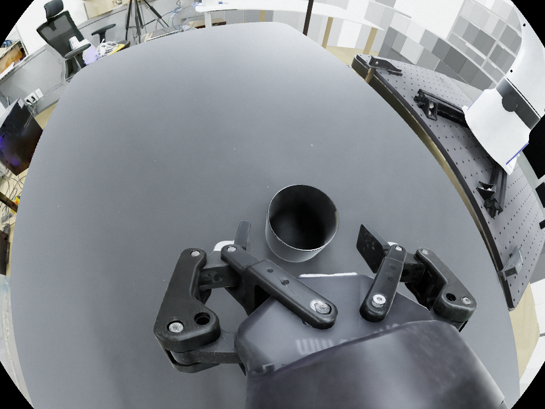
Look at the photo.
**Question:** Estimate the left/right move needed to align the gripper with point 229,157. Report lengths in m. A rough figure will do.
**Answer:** Around 0.07 m to the left.

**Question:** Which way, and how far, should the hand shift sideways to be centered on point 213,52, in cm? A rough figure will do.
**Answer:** Looks like 14 cm to the left.

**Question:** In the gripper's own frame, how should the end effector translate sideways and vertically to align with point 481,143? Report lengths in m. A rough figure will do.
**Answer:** It's 0.39 m to the right and 0.09 m up.

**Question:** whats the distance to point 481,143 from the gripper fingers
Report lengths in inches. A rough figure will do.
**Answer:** The fingertips are 16 in from point 481,143.

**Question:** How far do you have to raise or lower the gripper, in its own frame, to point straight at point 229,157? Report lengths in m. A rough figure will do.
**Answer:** Shift 0.04 m up.

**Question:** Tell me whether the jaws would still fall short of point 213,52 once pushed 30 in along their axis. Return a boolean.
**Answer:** False

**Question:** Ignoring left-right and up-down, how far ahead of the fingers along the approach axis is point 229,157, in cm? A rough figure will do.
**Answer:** Point 229,157: 9 cm.

